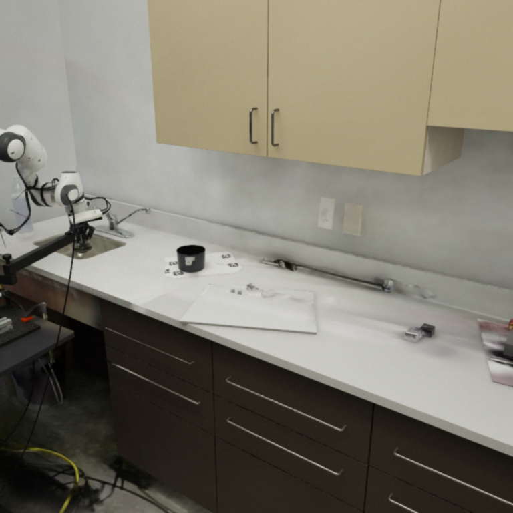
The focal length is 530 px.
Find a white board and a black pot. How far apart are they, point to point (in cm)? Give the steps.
White board: at (271, 306), depth ≈ 176.8 cm
Black pot: at (192, 257), depth ≈ 202.4 cm
Offset in the image plane ≈ 33.9 cm
Depth offset = 202.4 − 176.8 = 25.6 cm
Total distance = √(offset in the image plane² + depth offset²) = √(33.9² + 25.6²) = 42.5 cm
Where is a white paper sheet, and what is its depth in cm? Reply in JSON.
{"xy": [216, 259], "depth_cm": 220.0}
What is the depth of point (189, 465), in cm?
192.9
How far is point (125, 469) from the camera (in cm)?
226.7
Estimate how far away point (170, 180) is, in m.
2.436
